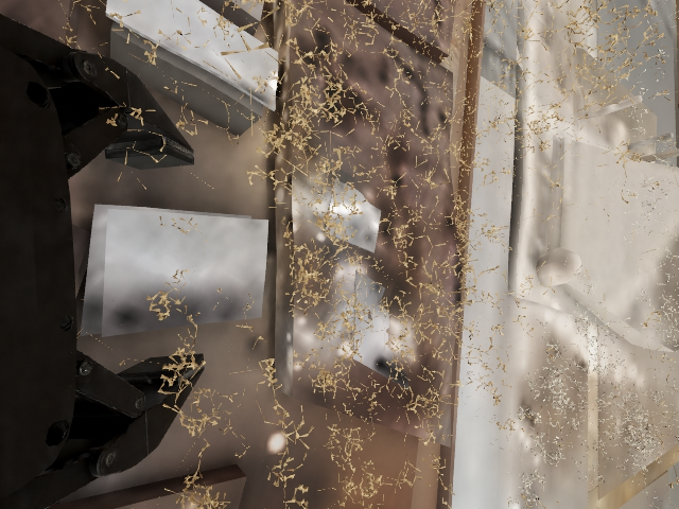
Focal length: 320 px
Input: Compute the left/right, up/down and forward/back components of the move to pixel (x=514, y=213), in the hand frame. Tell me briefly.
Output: Estimate: 263 mm right, 54 mm up and 269 mm forward.
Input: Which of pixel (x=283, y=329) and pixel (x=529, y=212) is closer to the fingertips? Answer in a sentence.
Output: Pixel (x=283, y=329) is the nearer one.
